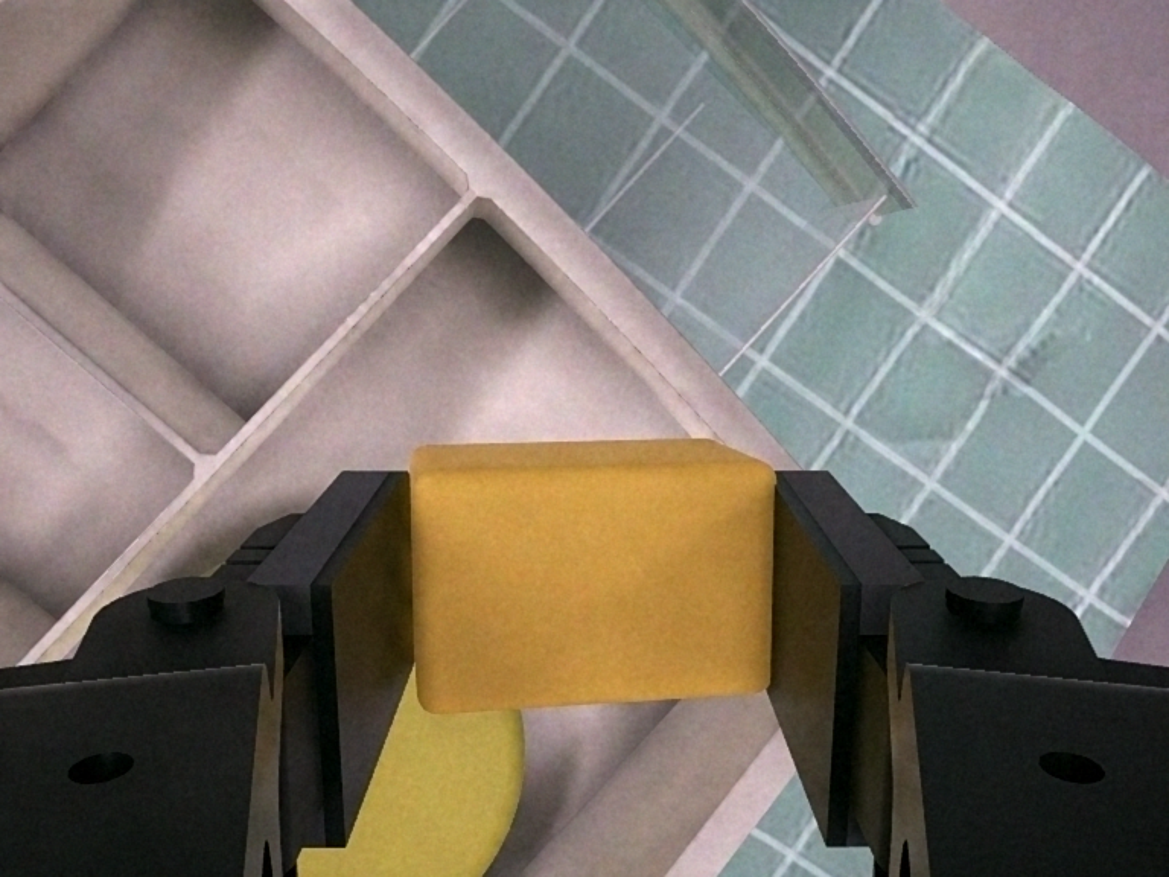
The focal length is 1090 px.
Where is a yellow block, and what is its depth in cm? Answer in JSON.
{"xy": [566, 521], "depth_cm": 10.4}
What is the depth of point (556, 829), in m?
0.19
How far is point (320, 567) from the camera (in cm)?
8.5
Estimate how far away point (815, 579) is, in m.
0.09
